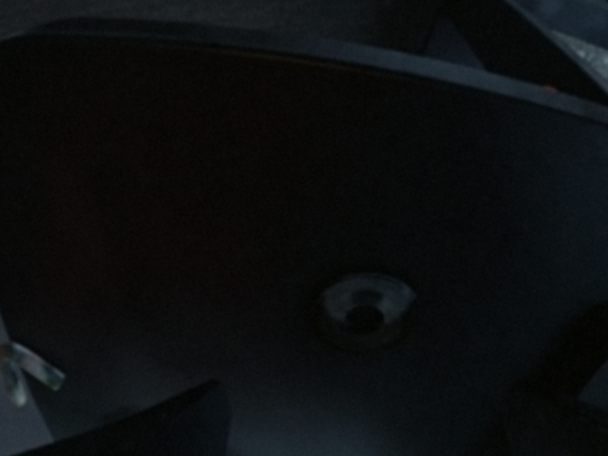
Tell me the width of the washer in the real world.
Options: 53 millimeters | 25 millimeters
=> 25 millimeters
Tell me the distance from the viewpoint to the washer.
Options: 127 millimeters | 206 millimeters | 78 millimeters
=> 127 millimeters
